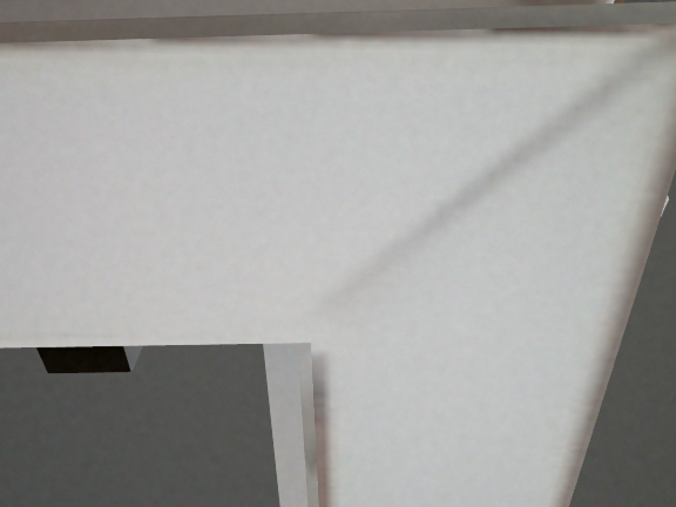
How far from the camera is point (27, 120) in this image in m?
0.075

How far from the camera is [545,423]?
102 mm

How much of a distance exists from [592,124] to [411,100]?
0.066 feet

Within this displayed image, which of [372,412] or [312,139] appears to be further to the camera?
[372,412]

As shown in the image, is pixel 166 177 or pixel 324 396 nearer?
pixel 166 177

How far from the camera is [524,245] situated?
0.083 meters

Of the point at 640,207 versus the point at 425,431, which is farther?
the point at 425,431

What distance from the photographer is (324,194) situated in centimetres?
8.0

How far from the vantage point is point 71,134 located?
0.250 ft

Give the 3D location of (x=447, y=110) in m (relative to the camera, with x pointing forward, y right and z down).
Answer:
(0.073, 0.012, -0.016)

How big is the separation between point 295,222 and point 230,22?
0.024 m

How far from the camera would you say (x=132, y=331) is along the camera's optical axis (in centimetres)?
9.3

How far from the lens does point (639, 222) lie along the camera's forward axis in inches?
3.18

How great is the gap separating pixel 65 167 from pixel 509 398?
0.068m

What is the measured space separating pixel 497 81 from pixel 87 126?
0.045 metres

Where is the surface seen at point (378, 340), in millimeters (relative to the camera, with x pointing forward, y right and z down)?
(93, 6, 12)

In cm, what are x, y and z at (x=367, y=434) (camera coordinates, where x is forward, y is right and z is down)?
(10.5, 0.5, 2.8)

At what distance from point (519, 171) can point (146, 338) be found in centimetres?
5.5

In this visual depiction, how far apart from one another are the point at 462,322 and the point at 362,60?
0.039 meters

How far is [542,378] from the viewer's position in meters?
0.097

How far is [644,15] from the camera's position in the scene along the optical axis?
0.227 ft
